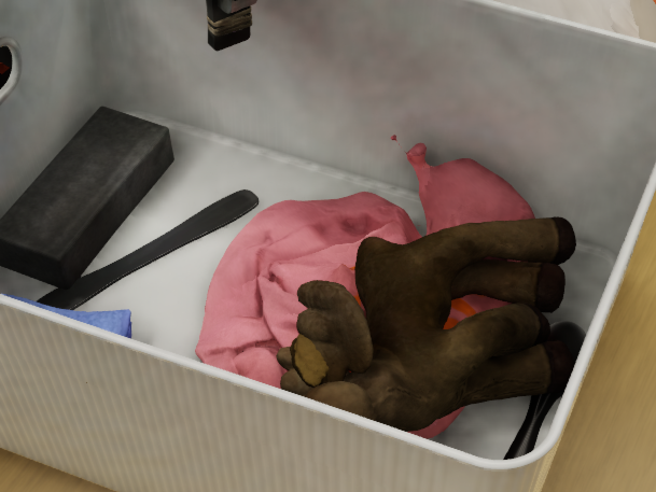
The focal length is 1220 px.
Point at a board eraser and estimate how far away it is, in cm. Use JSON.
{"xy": [56, 209], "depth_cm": 73.7}
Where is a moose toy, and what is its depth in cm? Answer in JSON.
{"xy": [446, 369], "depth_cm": 61.9}
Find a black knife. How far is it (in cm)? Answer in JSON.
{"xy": [168, 241], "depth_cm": 75.9}
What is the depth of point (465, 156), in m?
0.76
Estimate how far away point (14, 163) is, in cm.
73.8
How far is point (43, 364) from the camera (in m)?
0.56
